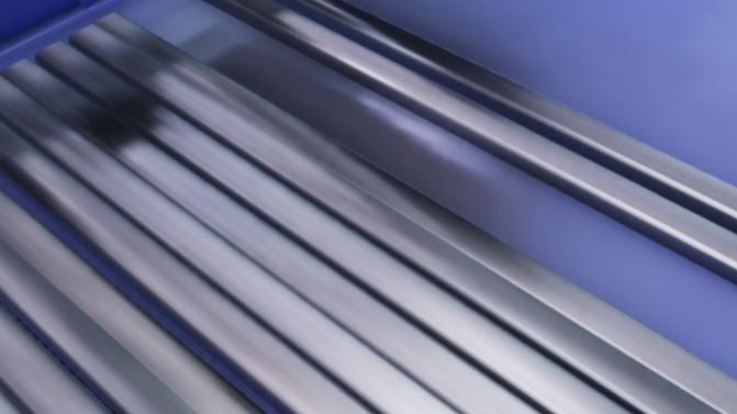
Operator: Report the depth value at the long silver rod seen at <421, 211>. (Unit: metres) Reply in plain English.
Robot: Its depth is about 0.150 m.
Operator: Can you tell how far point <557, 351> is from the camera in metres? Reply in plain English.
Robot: 0.128 m.
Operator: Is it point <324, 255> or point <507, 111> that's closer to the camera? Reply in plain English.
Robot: It's point <324, 255>.
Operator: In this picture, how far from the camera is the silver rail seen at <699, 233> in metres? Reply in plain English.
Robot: Around 0.147 m.
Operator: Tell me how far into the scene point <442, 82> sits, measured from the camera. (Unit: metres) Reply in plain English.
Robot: Roughly 0.185 m.
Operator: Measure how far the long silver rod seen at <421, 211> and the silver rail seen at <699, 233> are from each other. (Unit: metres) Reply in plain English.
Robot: That's roughly 0.053 m.
